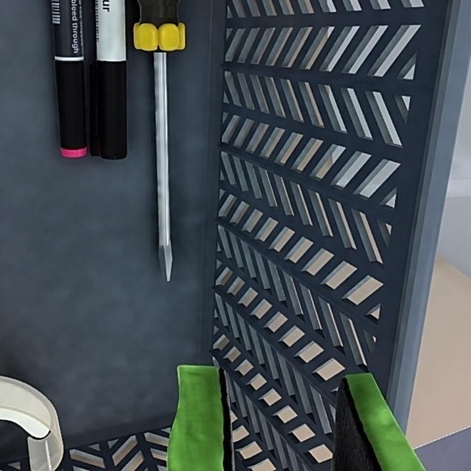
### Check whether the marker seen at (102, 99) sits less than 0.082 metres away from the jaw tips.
Nope.

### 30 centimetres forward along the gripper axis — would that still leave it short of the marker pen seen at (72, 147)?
Nope.

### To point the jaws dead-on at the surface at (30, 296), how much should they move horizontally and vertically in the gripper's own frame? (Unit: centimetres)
Go 9.0 centimetres left and 2.3 centimetres down.

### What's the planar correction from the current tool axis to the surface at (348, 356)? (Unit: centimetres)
The gripper should go 2.8 centimetres right and 1.7 centimetres down.

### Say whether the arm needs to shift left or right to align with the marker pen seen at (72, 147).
Hmm, left.

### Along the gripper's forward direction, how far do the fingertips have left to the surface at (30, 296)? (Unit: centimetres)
Around 13.0 centimetres to go.

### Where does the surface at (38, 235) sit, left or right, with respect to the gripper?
The surface at (38, 235)? left.

